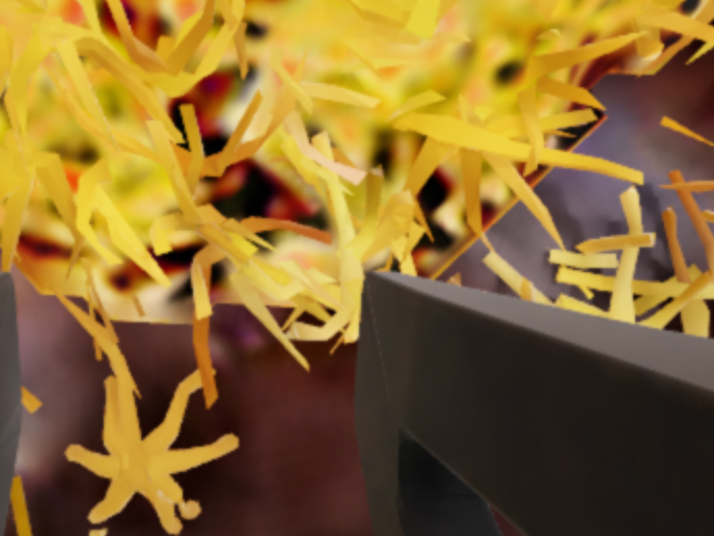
The camera is separated from the tan-yellow floret at pixel (154, 460) by 10 centimetres.
Pixel (679, 431) has a depth from the camera of 3 centimetres.
The estimated depth of pixel (123, 96) from the camera is 10 centimetres.
In this image, the depth of pixel (71, 204) is roughly 10 centimetres.
Pixel (522, 287) is at a depth of 11 centimetres.
In this image, the depth of pixel (488, 111) is roughly 11 centimetres.
